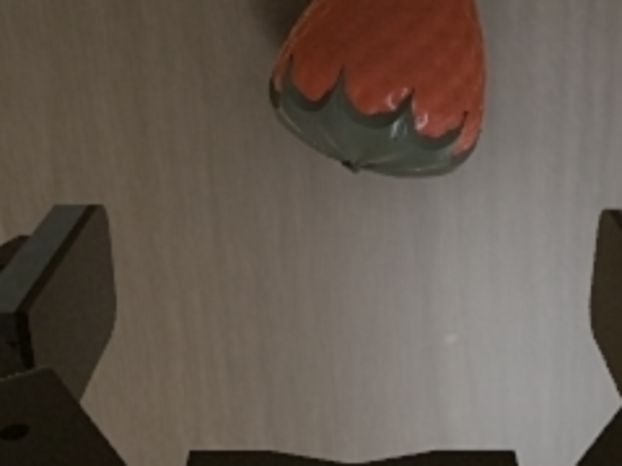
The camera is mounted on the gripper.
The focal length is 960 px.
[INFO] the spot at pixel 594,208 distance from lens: 230 mm
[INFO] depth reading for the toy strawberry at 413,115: 178 mm
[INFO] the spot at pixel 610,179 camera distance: 227 mm
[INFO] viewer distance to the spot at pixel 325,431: 258 mm
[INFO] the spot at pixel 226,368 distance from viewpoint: 252 mm
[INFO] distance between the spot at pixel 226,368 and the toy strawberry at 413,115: 102 mm
